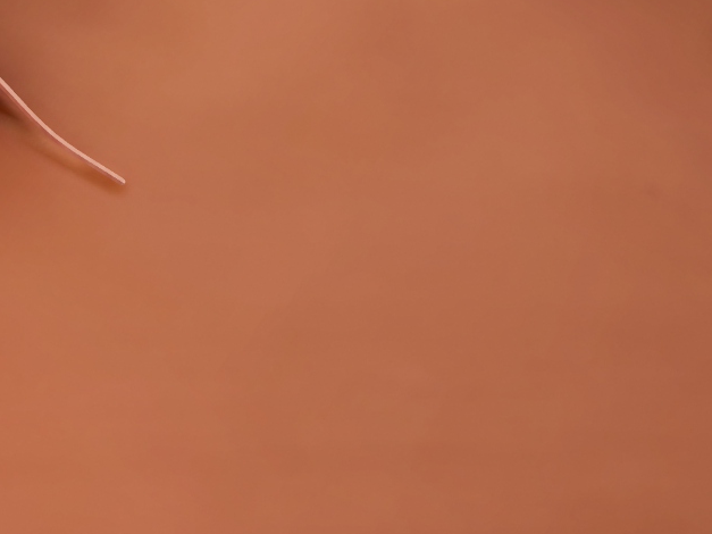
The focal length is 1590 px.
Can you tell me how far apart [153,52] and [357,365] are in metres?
0.046

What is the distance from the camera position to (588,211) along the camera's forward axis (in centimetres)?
19.5

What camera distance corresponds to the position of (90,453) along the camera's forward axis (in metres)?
0.159

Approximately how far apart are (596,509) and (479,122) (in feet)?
0.174

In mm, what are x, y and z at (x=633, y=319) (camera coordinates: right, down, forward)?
(33, 6, 188)

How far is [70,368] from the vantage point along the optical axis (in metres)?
0.164

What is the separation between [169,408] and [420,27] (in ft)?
0.217

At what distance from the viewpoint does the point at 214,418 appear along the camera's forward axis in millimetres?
165

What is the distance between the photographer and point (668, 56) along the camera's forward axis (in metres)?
0.215

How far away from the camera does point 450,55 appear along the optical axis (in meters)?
0.203

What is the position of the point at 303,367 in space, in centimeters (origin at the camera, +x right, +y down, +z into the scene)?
(-0.6, 1.1, 17.2)

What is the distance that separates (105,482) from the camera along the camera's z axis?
158 mm

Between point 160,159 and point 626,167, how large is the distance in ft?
0.195

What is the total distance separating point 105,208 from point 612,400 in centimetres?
6.1

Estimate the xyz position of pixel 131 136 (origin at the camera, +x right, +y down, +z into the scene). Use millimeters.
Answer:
(-25, -15, 183)

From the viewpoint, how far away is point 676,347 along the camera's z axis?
187 millimetres

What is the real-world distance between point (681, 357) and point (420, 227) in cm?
3.4

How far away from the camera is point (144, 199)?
0.178 metres
